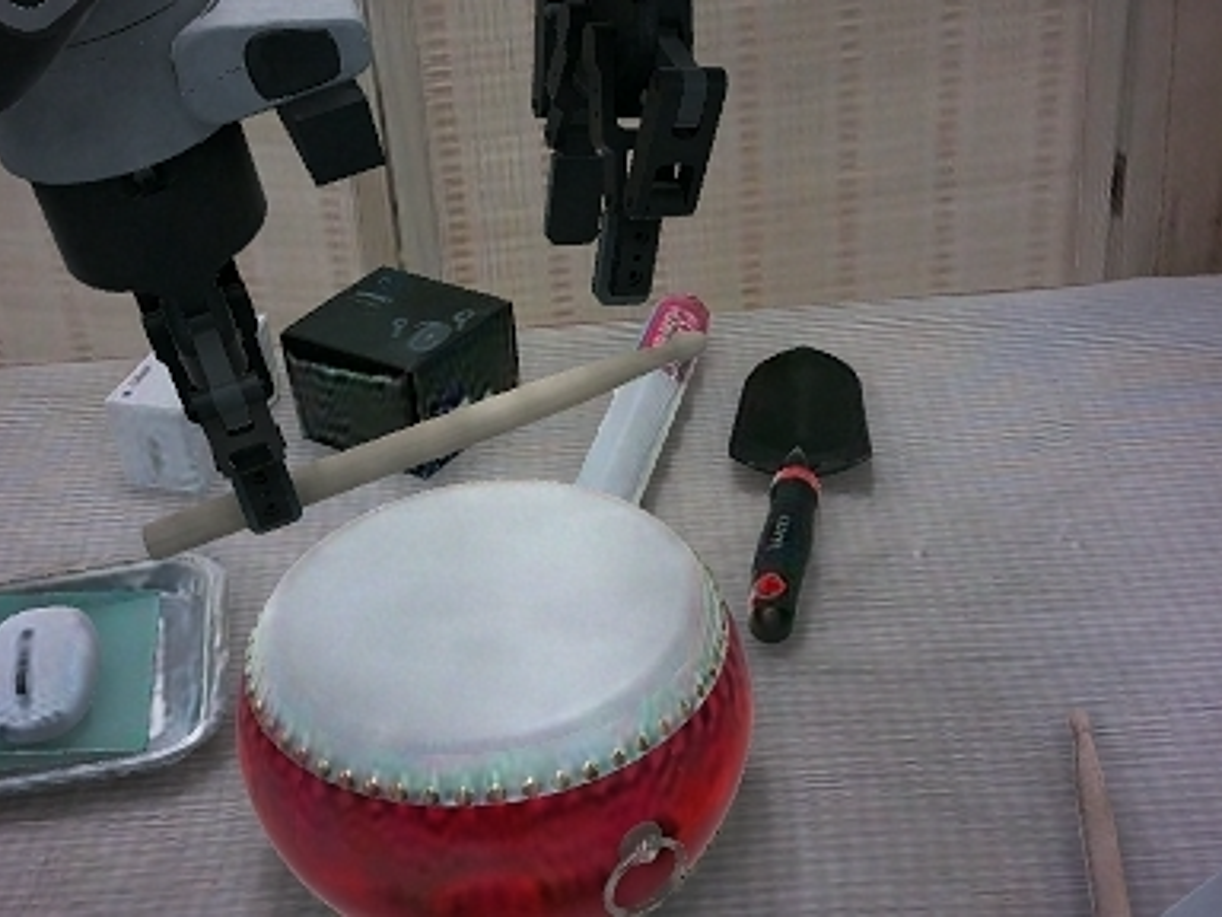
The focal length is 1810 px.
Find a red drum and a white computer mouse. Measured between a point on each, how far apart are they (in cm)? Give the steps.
Red drum: pixel (536, 737), depth ≈ 73.9 cm
White computer mouse: pixel (49, 676), depth ≈ 95.2 cm
Difference across the image ≈ 26.1 cm
Depth difference = 95.2 - 73.9 = 21.3 cm
Total distance = √(difference across the image² + depth difference²) = √(26.1² + 21.3²) = 33.7 cm
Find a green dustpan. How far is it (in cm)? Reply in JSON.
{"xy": [125, 686], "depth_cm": 98.8}
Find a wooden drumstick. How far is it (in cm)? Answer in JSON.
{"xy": [307, 482], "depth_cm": 72.3}
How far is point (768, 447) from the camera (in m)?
1.129
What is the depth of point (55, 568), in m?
1.056
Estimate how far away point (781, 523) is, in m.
1.022
